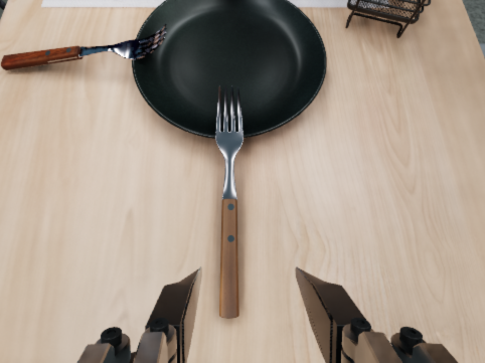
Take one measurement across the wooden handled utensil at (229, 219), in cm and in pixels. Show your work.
Real span ~ 16.3 cm
Edge pixels: (229, 131), (229, 318)
Span in pixels = 318 - 131 = 187 px
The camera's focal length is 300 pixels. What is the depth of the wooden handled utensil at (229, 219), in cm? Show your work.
Depth = focal length * real span / span in pixels = 300 * 16.3 / 187 = 26.1 cm
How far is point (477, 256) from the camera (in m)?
0.279
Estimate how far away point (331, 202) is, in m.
0.298
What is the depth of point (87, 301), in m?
0.264
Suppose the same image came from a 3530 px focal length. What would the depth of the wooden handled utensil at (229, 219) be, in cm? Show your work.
Depth = focal length * real span / span in pixels = 3530 * 16.3 / 187 = 307.7 cm
